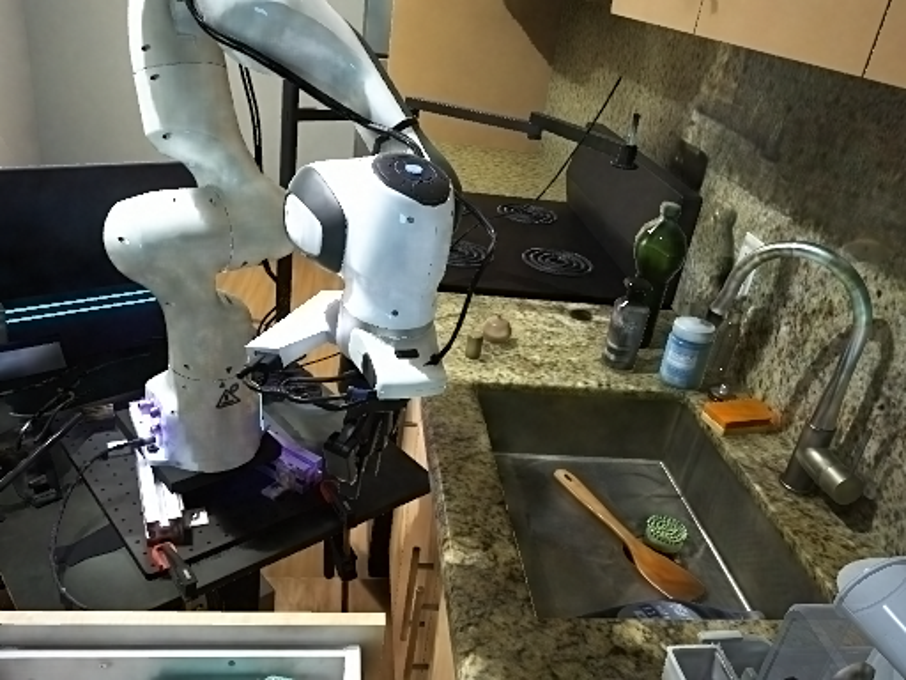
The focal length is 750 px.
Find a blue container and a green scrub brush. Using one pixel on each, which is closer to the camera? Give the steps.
Blue container: at (694, 356), depth ≈ 132.0 cm
Green scrub brush: at (667, 540), depth ≈ 117.4 cm
Compare the depths: 117.4 < 132.0
Closer to the camera: green scrub brush
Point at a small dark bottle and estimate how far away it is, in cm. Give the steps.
Pixel: (616, 358)
Opposite edges: (616, 370), (636, 290)
Size in the image = √((636 - 616)² + (370 - 290)²) = 82 px
Real size ≈ 15.5 cm
Depth = focal length · real size / size in the image = 750 · 15.5 / 82 = 141.8 cm
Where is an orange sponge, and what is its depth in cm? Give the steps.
Pixel: (756, 418)
Opposite edges: (704, 421), (767, 414)
Size in the image = √((767 - 704)² + (421 - 414)²) = 63 px
Real size ≈ 10.7 cm
Depth = focal length · real size / size in the image = 750 · 10.7 / 63 = 127.4 cm
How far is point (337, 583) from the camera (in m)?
1.960
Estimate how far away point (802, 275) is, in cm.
123.9
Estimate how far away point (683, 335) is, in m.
1.312
